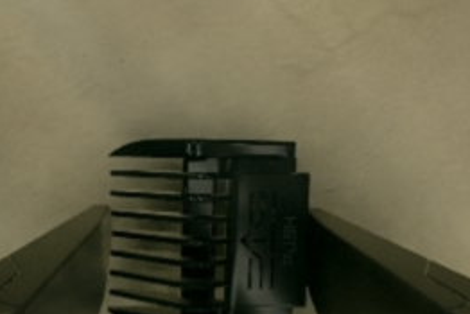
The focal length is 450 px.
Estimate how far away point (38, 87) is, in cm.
13.1
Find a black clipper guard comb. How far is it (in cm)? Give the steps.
Location: (264, 277)
Edge pixels: (138, 239), (306, 239)
Size in pixels = 306 − 138 = 168 px
Actual size ≈ 4.0 cm
Depth = focal length × actual size / size in pixels = 450 × 4.0 / 168 = 10.7 cm
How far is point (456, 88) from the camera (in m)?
0.135
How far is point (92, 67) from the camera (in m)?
0.132
